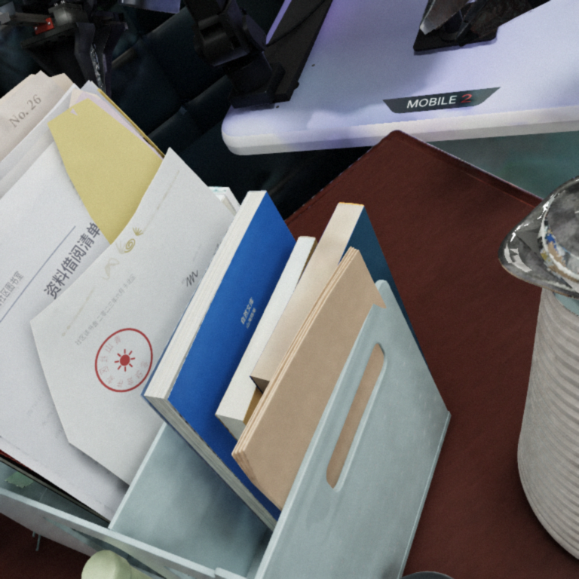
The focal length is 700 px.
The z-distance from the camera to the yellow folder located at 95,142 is 478 mm.
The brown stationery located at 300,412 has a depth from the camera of 375 mm.
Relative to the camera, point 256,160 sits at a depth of 1538 mm.
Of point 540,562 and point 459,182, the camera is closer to point 540,562.
